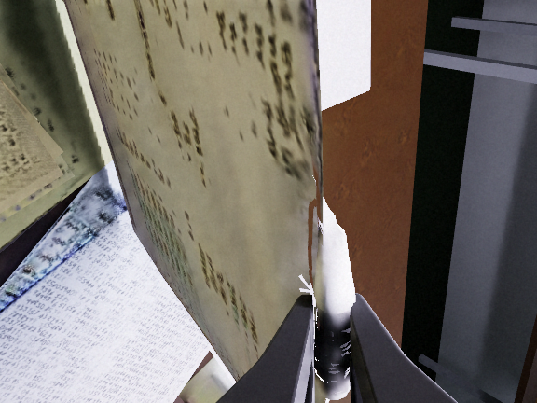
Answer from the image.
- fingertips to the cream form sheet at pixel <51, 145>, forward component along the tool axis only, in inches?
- 7.3 in
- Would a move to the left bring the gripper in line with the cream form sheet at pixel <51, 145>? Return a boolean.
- True
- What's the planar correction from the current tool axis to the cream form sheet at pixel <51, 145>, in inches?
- Left: 6.6 in / down: 1.4 in
